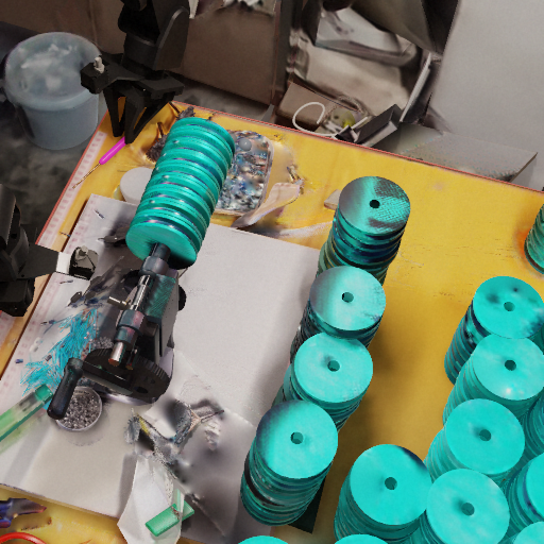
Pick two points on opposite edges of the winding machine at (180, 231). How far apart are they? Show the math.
Physical size ≈ 32.1 cm
Endpoints: (107, 398), (226, 129)
Size in the image = √((226 − 107)² + (398 − 129)²) = 294 px
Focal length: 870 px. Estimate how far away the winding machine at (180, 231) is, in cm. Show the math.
Depth = focal length × physical size / size in the image = 870 × 32.1 / 294 = 95.0 cm
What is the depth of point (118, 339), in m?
0.809
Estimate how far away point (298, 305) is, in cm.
103.8
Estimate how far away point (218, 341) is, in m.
1.007
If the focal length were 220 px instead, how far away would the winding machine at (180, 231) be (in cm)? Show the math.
Depth = focal length × physical size / size in the image = 220 × 32.1 / 294 = 24.0 cm
